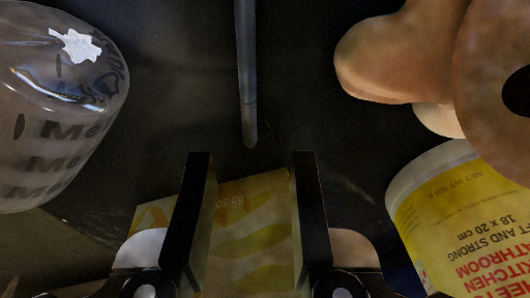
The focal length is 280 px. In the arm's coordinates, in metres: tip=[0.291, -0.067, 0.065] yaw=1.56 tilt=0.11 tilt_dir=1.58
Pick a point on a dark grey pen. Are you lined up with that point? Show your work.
Dark grey pen: at (243, 19)
Spot straight below the gripper: (244, 89)
Error right in the image ≈ 0.002 m
Error up in the image ≈ 0.032 m
Image right, in the arm's axes = (cos(yaw), sin(yaw)) = (cos(1.56), sin(1.56)) = (0.011, 1.000)
Image up, in the arm's axes = (-sin(yaw), cos(yaw)) = (-1.000, 0.011)
Move = error right × image right + error up × image up = 0.002 × (0.011, 1.000) + 0.032 × (-1.000, 0.011) = (-0.032, 0.002) m
New position = tip + move = (0.291, -0.067) + (-0.032, 0.002) = (0.259, -0.065) m
Distance to move = √((-0.032)² + 0.002²) = 0.032 m
Lined up (within 0.02 m)? 0.032 ≥ 0.02, so no
